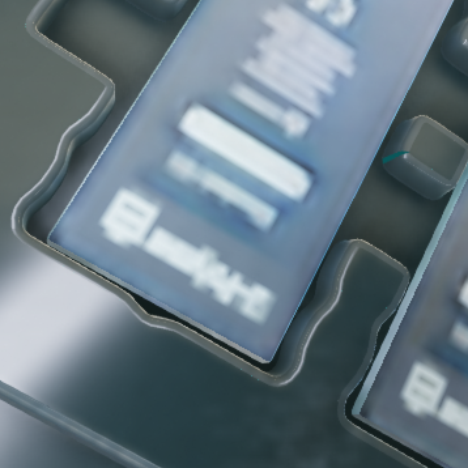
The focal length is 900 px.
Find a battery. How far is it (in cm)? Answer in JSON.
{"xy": [362, 7], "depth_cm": 17.7}
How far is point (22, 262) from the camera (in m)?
0.140
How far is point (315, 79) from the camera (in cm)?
17.0
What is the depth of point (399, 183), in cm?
17.6
